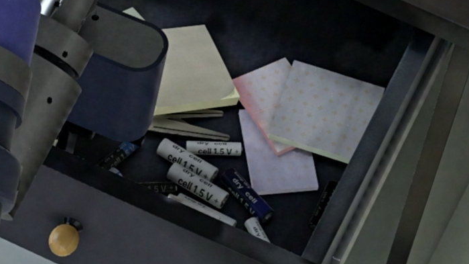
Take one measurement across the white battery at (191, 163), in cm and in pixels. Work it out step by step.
True span ≈ 5.1 cm
Endpoints: (159, 144), (215, 177)
Apparent span = √((215 - 159)² + (177 - 144)²) = 65 px
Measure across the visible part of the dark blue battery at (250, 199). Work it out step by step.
True span ≈ 5.1 cm
Endpoints: (224, 171), (269, 219)
Apparent span = √((269 - 224)² + (219 - 171)²) = 66 px
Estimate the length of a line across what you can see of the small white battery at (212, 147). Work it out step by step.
True span ≈ 4.4 cm
Endpoints: (186, 147), (242, 149)
Apparent span = √((242 - 186)² + (149 - 147)²) = 56 px
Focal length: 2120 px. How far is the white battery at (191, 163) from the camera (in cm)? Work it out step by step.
Depth = focal length · true span / apparent span = 2120 · 5.1 / 65 = 166.3 cm
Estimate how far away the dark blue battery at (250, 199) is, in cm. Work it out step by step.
Depth = focal length · true span / apparent span = 2120 · 5.1 / 66 = 163.8 cm
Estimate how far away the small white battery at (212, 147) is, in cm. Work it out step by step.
Depth = focal length · true span / apparent span = 2120 · 4.4 / 56 = 166.6 cm
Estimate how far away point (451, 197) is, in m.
2.152
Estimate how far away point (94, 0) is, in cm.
136.2
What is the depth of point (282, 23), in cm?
175.0
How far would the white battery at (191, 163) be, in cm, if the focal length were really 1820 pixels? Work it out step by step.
Depth = focal length · true span / apparent span = 1820 · 5.1 / 65 = 142.8 cm
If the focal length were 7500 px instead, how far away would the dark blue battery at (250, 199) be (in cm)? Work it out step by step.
Depth = focal length · true span / apparent span = 7500 · 5.1 / 66 = 579.5 cm
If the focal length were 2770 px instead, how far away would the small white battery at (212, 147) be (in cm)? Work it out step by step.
Depth = focal length · true span / apparent span = 2770 · 4.4 / 56 = 217.6 cm
